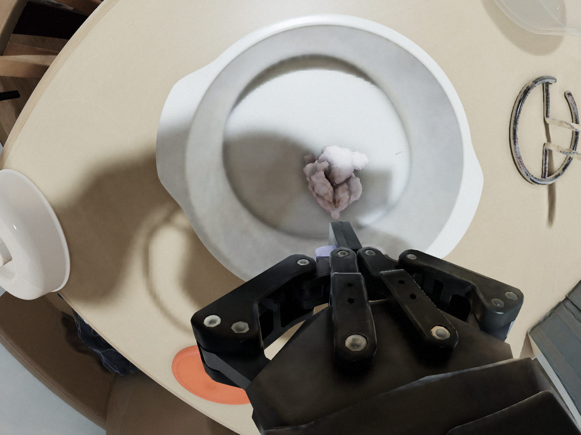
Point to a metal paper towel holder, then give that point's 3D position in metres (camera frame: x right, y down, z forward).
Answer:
[524, 92], at (0.252, -0.134, 0.219)

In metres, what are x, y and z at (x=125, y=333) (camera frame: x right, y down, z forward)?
(-0.252, 0.177, 0.369)

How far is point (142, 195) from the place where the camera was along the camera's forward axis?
0.280 m

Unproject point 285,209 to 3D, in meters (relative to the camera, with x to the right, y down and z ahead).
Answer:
(-0.005, -0.008, 0.281)

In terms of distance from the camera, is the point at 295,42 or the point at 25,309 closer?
the point at 295,42

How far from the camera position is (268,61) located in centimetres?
20.8

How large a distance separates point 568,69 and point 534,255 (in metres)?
0.261

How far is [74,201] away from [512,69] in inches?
20.57

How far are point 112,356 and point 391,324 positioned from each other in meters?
1.071

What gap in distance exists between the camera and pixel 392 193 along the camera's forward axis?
0.274 m

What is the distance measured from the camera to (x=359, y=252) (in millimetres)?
125

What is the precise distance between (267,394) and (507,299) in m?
0.091

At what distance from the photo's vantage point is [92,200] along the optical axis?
0.927 feet

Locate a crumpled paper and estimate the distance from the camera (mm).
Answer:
[337, 181], 242 mm

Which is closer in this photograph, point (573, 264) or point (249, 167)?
point (249, 167)

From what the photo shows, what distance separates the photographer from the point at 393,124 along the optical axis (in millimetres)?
246

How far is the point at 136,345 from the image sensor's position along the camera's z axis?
380 millimetres

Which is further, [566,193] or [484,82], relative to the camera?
[566,193]

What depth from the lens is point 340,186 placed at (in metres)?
0.245
